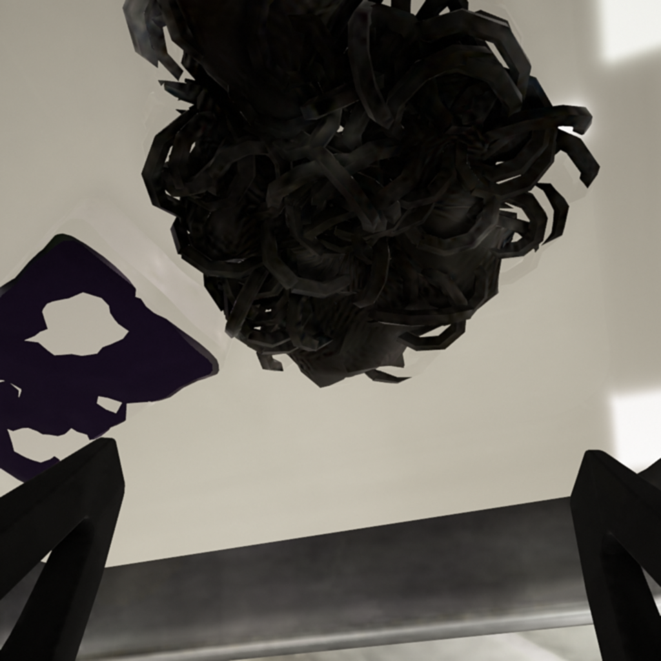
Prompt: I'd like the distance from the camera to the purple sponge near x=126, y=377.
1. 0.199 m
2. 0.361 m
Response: 1

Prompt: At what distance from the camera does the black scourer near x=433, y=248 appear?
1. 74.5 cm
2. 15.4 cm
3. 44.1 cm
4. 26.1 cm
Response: 2

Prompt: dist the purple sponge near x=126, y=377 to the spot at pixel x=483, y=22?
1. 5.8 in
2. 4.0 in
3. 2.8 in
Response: 1

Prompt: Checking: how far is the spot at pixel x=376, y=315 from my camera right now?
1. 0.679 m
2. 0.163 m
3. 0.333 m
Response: 2

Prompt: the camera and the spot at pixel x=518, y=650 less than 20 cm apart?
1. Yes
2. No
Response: 2

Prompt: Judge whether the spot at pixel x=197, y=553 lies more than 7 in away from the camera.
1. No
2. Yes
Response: 2

